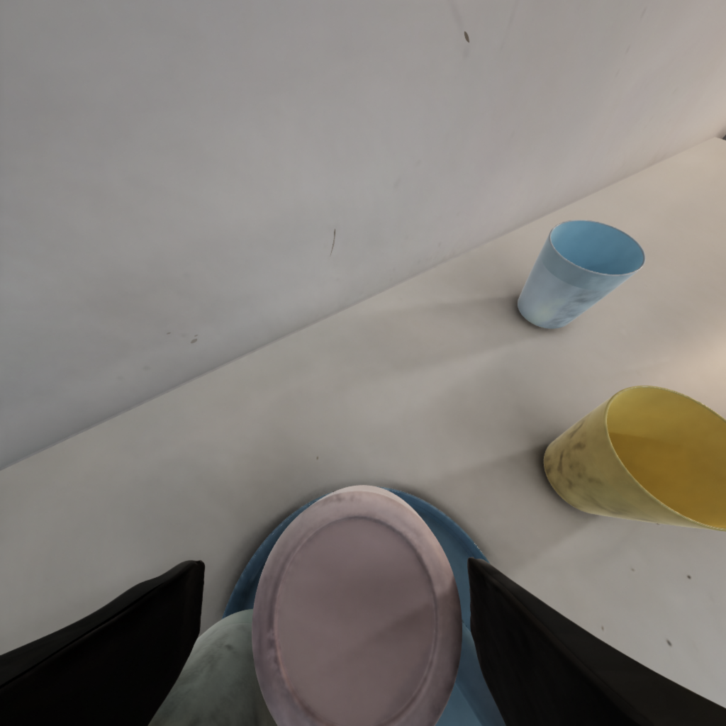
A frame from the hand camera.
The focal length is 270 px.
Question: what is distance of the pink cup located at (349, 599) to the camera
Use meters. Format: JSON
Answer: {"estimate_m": 0.072}

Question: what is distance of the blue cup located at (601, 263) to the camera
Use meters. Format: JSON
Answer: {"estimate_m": 0.264}

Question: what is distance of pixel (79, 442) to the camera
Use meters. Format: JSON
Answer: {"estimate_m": 0.234}

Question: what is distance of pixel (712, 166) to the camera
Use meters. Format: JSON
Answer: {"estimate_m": 0.470}

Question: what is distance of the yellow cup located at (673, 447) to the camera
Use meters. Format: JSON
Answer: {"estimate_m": 0.177}

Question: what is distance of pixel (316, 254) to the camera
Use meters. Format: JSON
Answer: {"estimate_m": 0.235}

